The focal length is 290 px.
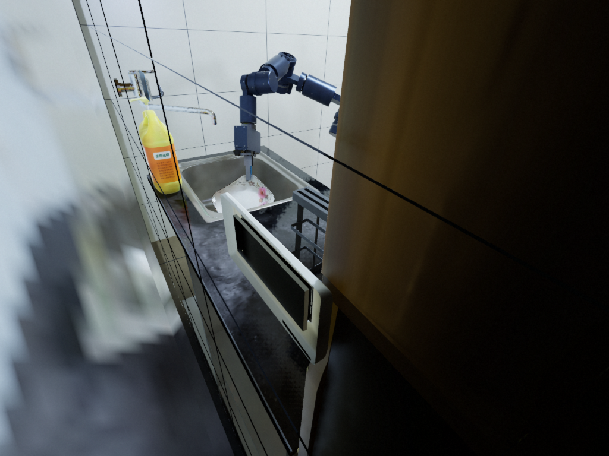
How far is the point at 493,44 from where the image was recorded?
7.2 centimetres

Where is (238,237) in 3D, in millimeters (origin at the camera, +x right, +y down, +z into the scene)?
(-63, 9, 271)

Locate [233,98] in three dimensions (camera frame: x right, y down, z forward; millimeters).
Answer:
(-435, -792, 1759)

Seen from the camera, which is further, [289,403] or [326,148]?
[326,148]

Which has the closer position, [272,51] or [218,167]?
[218,167]

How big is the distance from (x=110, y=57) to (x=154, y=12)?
29.8 centimetres

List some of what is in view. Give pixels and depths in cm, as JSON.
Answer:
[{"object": "metal dish rack", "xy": [320, 209], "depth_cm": 41.4}]

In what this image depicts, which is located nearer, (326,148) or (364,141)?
(364,141)

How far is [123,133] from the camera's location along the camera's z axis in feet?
5.010

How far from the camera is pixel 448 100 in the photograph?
0.085m

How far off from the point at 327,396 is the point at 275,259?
0.127 metres

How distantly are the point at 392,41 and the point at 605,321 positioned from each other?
0.098 metres

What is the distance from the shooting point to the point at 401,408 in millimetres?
157

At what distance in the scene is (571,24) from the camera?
6.0cm

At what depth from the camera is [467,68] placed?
0.078m

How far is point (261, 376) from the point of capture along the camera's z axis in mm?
433

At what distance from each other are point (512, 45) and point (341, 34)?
227.5cm

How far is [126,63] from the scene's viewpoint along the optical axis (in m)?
1.392
